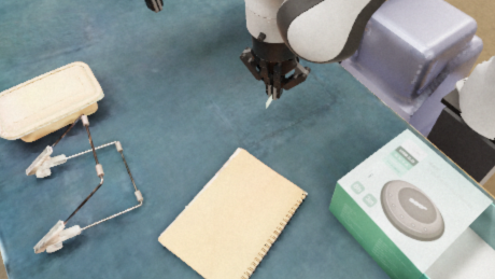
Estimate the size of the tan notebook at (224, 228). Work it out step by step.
Real size: about 20.4 cm
Edge pixels: (195, 270), (268, 167)
Size in pixels = sqrt((268 - 195)^2 + (270 - 167)^2) = 126 px
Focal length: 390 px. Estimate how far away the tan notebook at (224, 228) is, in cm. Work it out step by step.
Distance = focal length * real size / size in pixels = 390 * 20.4 / 126 = 63.1 cm
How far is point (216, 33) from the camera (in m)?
0.926
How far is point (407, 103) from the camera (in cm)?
98.4
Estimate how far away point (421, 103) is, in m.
0.972
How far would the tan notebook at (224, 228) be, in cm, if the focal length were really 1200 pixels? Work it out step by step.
Distance = focal length * real size / size in pixels = 1200 * 20.4 / 126 = 194.3 cm
